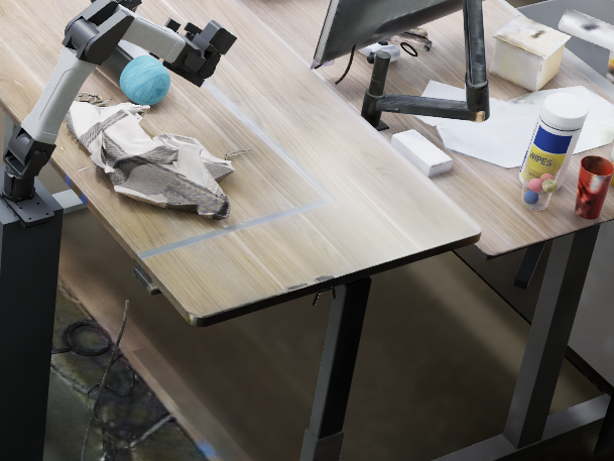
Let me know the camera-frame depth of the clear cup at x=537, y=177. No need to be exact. 4.5 m
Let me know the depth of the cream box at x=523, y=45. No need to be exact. 4.9 m
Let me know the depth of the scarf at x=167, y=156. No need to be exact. 4.3 m
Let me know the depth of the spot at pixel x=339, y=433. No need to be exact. 4.5 m
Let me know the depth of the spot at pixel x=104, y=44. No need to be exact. 4.0 m
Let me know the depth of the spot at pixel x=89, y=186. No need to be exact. 4.3 m
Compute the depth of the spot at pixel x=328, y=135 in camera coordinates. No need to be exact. 4.6 m
